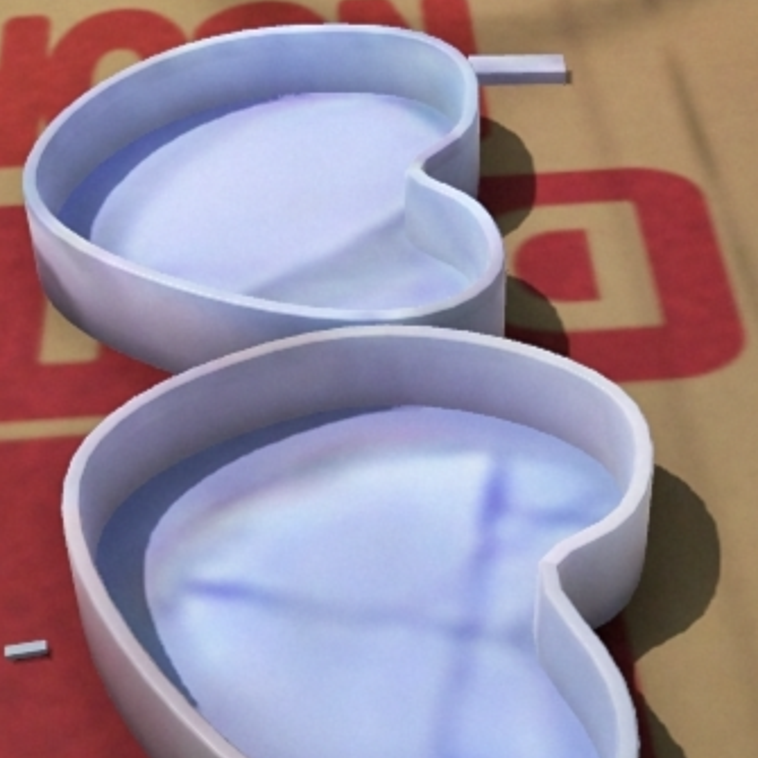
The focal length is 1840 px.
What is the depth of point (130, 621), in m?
0.239
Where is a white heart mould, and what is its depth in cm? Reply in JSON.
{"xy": [195, 259], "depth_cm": 29.6}
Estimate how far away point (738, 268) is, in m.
0.296
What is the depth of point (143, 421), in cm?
25.2
